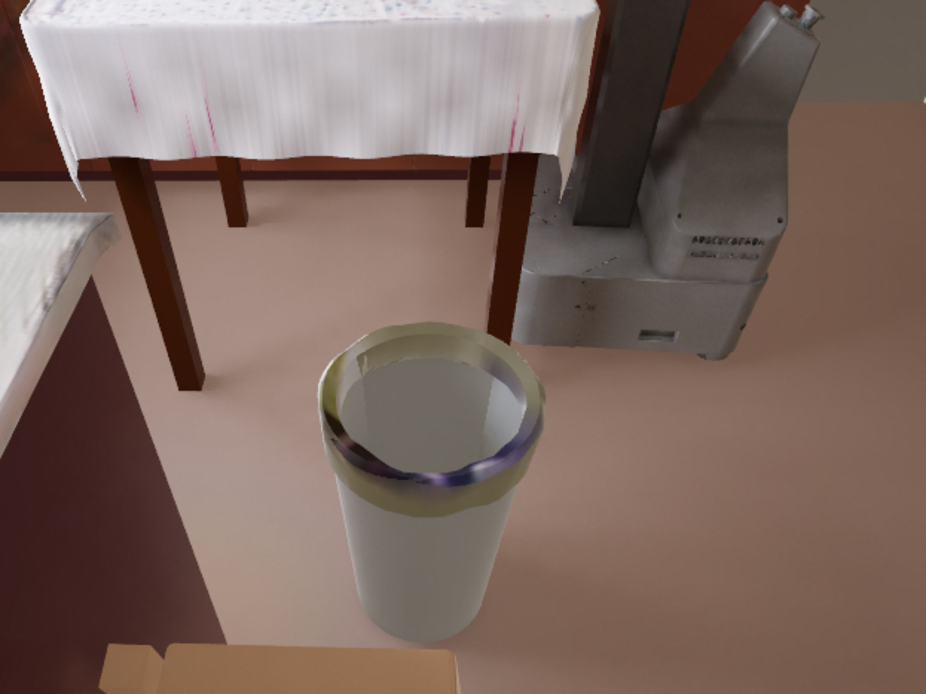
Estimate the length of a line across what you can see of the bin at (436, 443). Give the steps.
True span ≈ 26.5 cm
Edges: (324, 443), (509, 509)
Span in pixels = √((509 − 324)² + (509 − 443)²) = 196 px
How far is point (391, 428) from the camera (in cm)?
115.8
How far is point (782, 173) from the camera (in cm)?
139.8
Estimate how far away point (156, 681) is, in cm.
62.5
